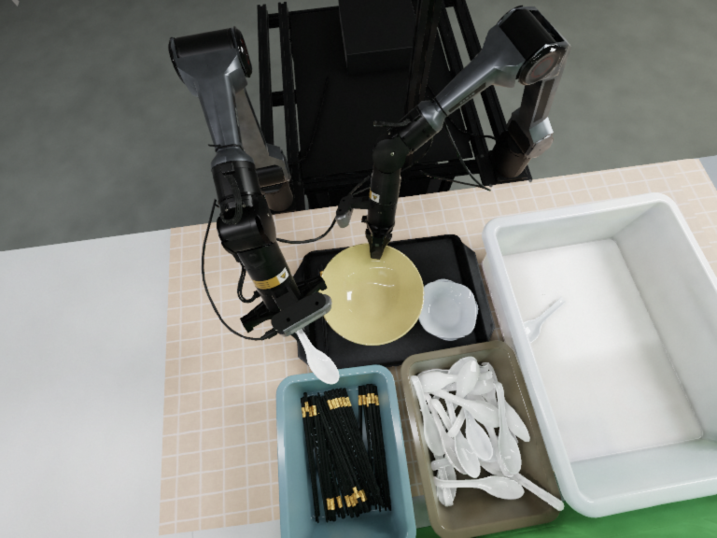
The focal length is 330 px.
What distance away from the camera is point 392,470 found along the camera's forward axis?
62.5cm

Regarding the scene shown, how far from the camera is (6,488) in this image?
0.68 metres

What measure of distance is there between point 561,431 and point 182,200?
185.3 cm

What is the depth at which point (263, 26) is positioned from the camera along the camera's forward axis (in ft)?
3.65

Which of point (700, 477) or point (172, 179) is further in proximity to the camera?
point (172, 179)

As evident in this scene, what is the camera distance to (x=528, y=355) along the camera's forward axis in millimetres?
586

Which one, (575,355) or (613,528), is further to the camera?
(575,355)

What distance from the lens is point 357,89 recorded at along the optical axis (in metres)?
1.04

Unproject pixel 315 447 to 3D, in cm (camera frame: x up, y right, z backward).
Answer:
(-36.0, -8.7, -67.1)

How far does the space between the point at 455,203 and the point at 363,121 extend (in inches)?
15.20

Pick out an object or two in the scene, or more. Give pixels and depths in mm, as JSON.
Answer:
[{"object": "large yellow bowl", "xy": [361, 305], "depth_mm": 747}, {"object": "white bowl", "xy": [454, 302], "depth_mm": 753}, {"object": "blue box", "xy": [290, 389], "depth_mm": 652}]

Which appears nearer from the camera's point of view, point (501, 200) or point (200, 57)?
point (200, 57)

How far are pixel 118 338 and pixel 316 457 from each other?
0.53 meters

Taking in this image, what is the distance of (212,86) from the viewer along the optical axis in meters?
0.44

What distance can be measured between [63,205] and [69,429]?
157.8cm

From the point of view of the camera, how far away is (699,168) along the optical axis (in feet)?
2.83

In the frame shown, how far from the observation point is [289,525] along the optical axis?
56.5cm

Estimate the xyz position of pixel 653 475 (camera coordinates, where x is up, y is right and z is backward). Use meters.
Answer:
(-0.341, 0.486, -0.550)
